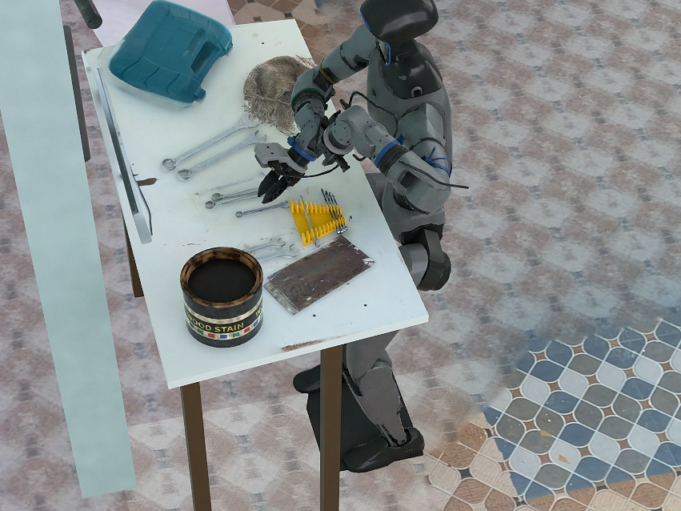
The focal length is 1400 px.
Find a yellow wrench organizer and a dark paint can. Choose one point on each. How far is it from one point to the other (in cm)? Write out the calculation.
Yellow wrench organizer: at (322, 215), depth ~ 287.4 cm
Dark paint can: at (225, 311), depth ~ 255.8 cm
Offset in the image plane ~ 26.2 cm
Depth offset = 287.4 - 255.8 = 31.6 cm
Total distance = sqrt(offset in the image plane**2 + depth offset**2) = sqrt(26.2**2 + 31.6**2) = 41.0 cm
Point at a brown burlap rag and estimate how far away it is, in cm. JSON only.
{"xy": [270, 92], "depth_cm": 311.4}
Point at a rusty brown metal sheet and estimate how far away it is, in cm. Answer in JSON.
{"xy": [344, 259], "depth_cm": 278.1}
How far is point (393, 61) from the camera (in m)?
2.632
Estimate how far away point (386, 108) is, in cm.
270.7
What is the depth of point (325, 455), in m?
3.015
